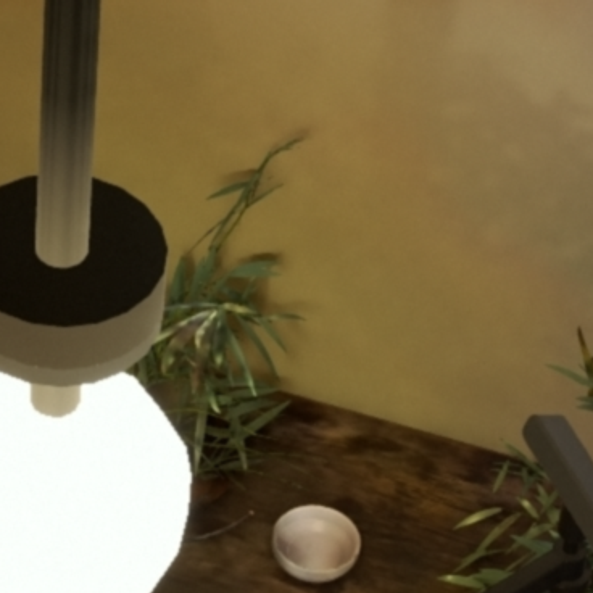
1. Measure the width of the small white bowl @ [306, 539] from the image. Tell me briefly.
The small white bowl @ [306, 539]: about 0.09 metres.
